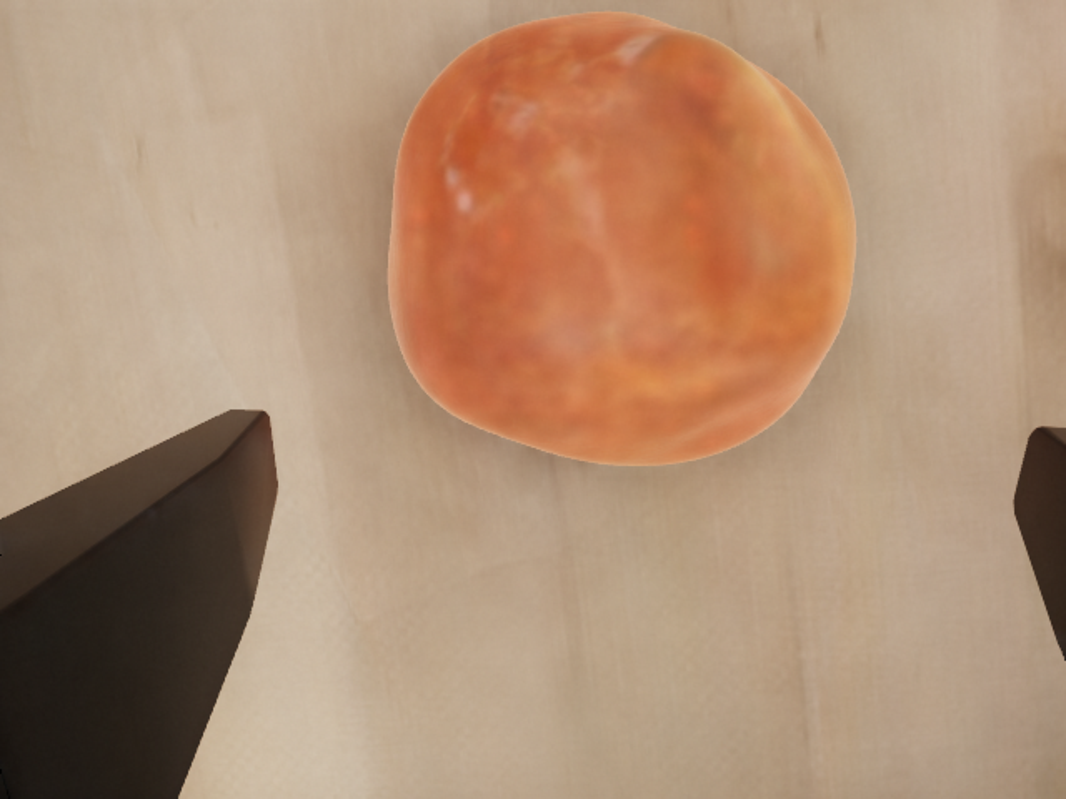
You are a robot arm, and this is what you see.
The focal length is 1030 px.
teleop here, will the red orange fruit fit between the pads at 3 cm open? Return JSON.
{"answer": false}

Camera-to-red orange fruit range in cm? Return JSON.
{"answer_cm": 13.8}

